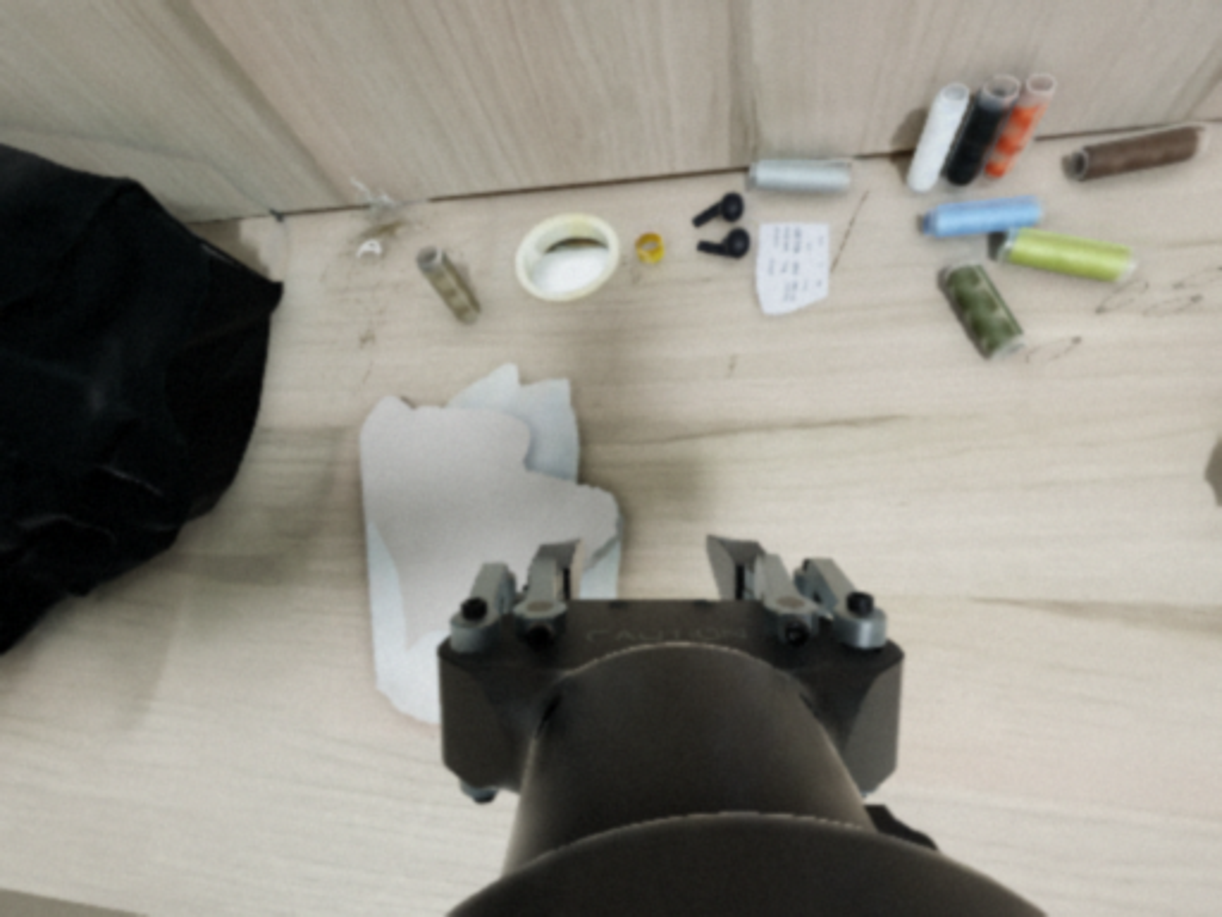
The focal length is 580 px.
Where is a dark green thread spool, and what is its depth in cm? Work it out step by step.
Pixel: (991, 314)
Edge pixels: (956, 265), (1013, 355)
Size in pixels = √((1013 - 956)² + (355 - 265)²) = 107 px
Real size ≈ 5.8 cm
Distance = focal length · real size / size in pixels = 580 · 5.8 / 107 = 31.4 cm
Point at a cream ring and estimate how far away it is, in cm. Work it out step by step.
Pixel: (585, 225)
Edge pixels: (530, 294), (603, 221)
Size in pixels = √((603 - 530)² + (294 - 221)²) = 103 px
Real size ≈ 7.2 cm
Distance = focal length · real size / size in pixels = 580 · 7.2 / 103 = 40.5 cm
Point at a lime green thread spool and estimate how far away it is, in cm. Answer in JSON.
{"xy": [1070, 259], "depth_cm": 31.3}
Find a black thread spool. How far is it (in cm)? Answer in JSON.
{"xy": [982, 134], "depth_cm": 32.4}
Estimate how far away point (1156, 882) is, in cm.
23.3
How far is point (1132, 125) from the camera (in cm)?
34.9
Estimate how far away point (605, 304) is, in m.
0.38
